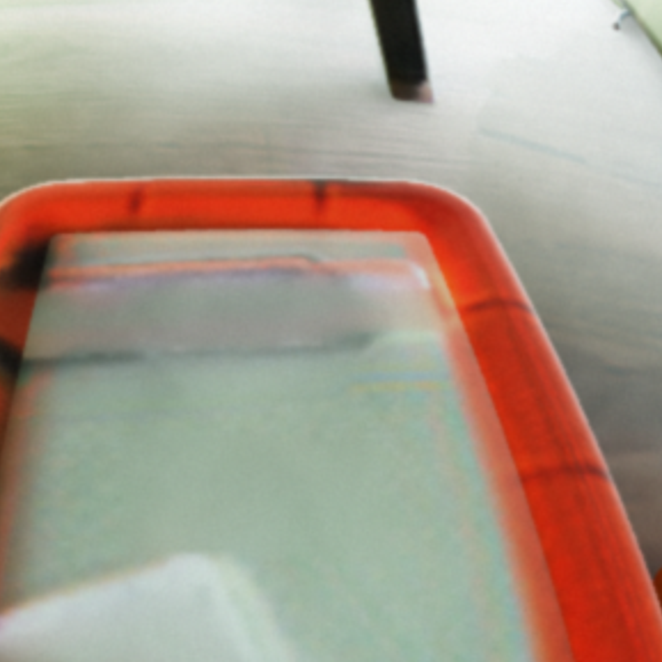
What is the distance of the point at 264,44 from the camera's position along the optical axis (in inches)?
8.93

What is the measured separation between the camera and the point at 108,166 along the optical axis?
159mm

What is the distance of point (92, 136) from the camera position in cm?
17.0

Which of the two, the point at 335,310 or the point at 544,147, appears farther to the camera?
the point at 544,147

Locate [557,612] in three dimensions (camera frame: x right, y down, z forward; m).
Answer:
(0.023, 0.027, 0.067)

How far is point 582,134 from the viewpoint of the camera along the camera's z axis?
7.96 inches

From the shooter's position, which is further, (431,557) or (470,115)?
(470,115)

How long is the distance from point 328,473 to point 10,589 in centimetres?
3.5

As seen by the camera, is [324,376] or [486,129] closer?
[324,376]

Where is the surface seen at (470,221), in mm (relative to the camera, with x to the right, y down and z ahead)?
(22, -17, 113)

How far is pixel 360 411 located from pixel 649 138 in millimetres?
171

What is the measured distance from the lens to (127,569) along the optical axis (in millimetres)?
65

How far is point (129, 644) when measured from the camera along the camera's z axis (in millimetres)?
59

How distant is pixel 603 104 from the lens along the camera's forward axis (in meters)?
0.224

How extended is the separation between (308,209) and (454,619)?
0.218ft

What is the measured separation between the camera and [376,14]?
0.676 feet

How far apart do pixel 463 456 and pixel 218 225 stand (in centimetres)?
5.1
